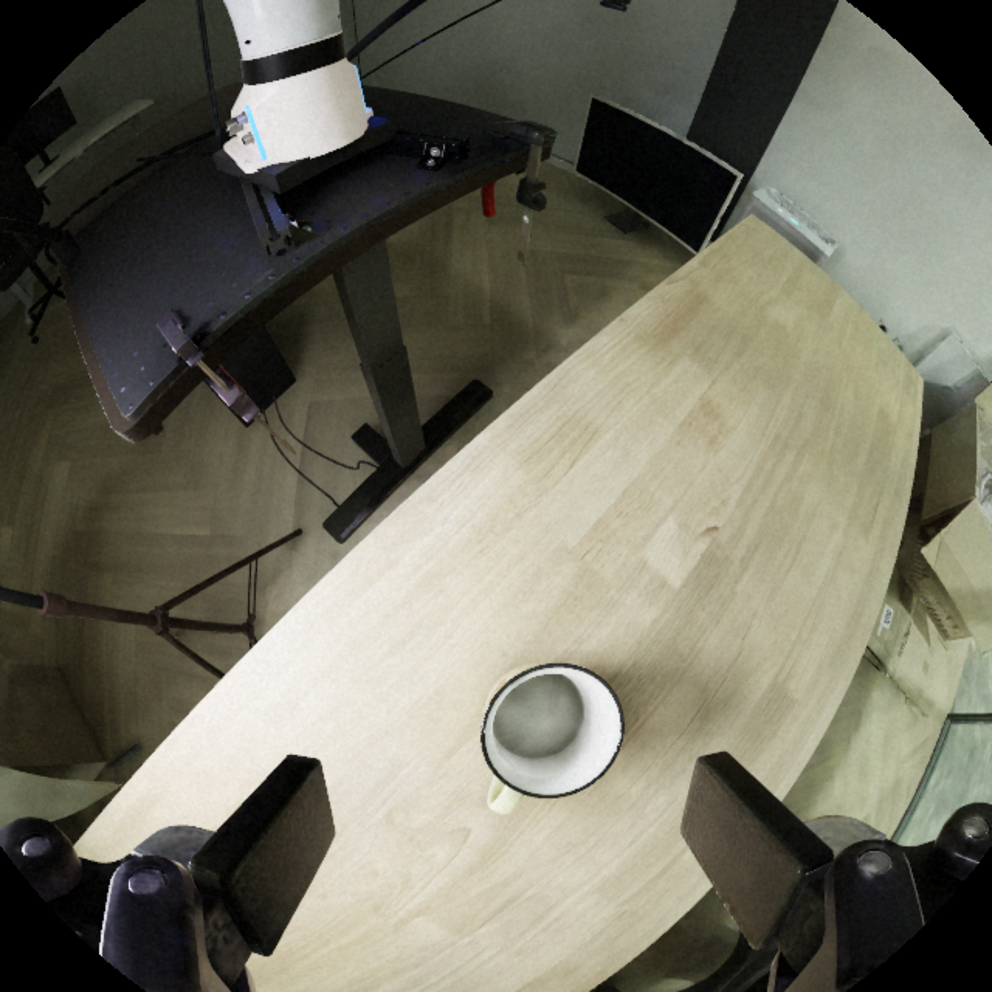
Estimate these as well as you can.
Prompt: What's the fingertip-to-target distance if the target is the white cup at column 549, row 706 in centimeters? A rough figure will do.
Response: about 27 centimeters

Prompt: How far is it, along the gripper's heading, from the fingertips to the spot at column 673, row 905 in centimeters? A rough figure will do.
Response: about 20 centimeters

Prompt: Forward distance along the gripper's pointing direction, fingertips to the spot at column 551, row 569 in centimeters? A rough figure will do.
Response: about 29 centimeters

Prompt: Teleop check — nudging the hand 7 centimeters forward, would it still be short of the spot at column 450, row 947? (Y/N)
Response: Y

Prompt: Does the end effector need a leftward or rightward shift to align with the spot at column 673, row 905?
Response: right

Prompt: The gripper needs to line up with the spot at column 551, row 569; what side-to-side move does that take in centimeters? A rough figure will do.
Response: right: 5 centimeters

